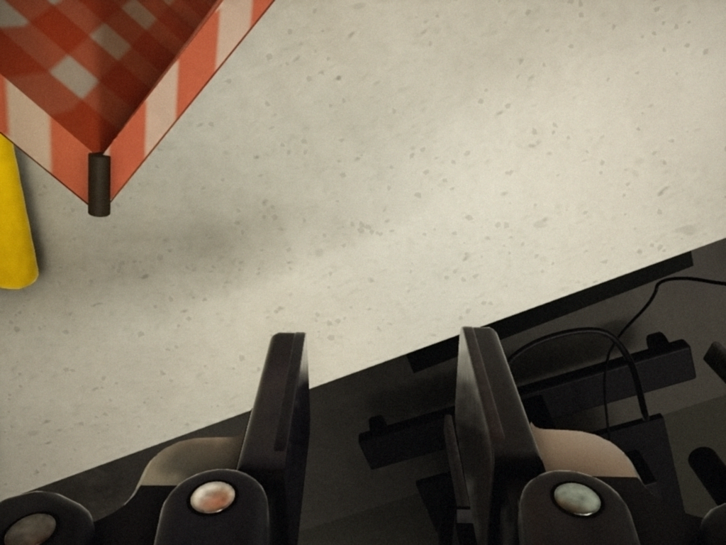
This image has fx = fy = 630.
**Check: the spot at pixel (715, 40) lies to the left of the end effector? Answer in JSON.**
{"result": false}

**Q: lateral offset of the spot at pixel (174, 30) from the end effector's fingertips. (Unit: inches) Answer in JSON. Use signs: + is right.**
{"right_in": -1.3}

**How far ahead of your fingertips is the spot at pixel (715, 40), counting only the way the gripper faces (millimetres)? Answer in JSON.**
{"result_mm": 63}

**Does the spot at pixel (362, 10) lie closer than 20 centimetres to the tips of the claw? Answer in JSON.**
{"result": true}

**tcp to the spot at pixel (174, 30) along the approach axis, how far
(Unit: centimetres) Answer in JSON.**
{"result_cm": 0.7}

